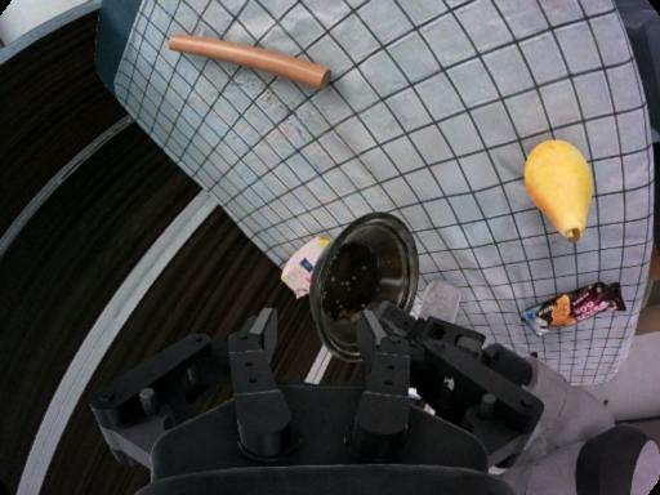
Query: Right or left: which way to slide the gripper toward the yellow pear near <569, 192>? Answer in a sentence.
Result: Compared with the jaws, the yellow pear near <569, 192> is off to the right.
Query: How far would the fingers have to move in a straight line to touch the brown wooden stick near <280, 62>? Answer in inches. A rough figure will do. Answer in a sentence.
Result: The straight-line distance between the gripper tips and the brown wooden stick near <280, 62> is 10 inches.
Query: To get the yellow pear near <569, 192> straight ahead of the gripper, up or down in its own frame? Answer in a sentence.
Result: To aim directly at the yellow pear near <569, 192>, the end effector must shift, in its own frame, up.
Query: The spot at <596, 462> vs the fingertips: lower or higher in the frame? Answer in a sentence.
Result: In the frame, the spot at <596, 462> appears lower than the fingertips.
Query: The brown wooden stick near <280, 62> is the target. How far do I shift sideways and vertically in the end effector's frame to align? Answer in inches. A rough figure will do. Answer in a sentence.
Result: The alignment correction needed for the brown wooden stick near <280, 62> in the tool frame is 2 inches to the left and 9 inches up.
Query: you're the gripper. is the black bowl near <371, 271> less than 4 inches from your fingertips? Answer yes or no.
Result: No.
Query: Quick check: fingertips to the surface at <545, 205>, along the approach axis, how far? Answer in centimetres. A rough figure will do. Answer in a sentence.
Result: The surface at <545, 205> lies ahead of the gripper tips, along the gripper axis, by 4 centimetres.
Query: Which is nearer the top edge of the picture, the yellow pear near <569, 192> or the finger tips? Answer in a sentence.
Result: The yellow pear near <569, 192> is closer to the top edge than the finger tips.
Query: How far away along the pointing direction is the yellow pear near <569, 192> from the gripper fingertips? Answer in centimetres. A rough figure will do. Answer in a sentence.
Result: The axial distance from the jaws to the yellow pear near <569, 192> is 2 centimetres.
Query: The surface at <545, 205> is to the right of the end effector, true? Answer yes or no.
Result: Yes.
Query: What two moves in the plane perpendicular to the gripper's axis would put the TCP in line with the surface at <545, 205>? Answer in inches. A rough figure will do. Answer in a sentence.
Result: The sideways and vertical offset from the gripper's axis to the surface at <545, 205> is 8 inches to the right and 3 inches up.
